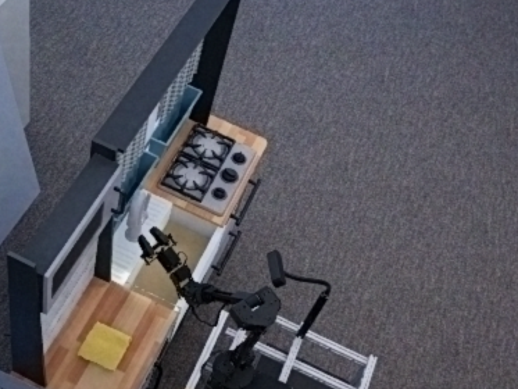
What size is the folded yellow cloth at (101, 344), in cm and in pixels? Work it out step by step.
True size ≈ 10.5 cm
Endpoints: (86, 336), (123, 355)
Apparent size = sqrt((123 - 86)^2 + (355 - 336)^2) = 42 px
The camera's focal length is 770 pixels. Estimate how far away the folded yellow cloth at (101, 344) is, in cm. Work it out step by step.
Distance = focal length * true size / apparent size = 770 * 10.5 / 42 = 192.5 cm
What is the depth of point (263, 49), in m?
3.474
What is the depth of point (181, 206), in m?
2.212
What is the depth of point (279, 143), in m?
3.145
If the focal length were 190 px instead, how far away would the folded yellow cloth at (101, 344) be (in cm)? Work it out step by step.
Distance = focal length * true size / apparent size = 190 * 10.5 / 42 = 47.5 cm
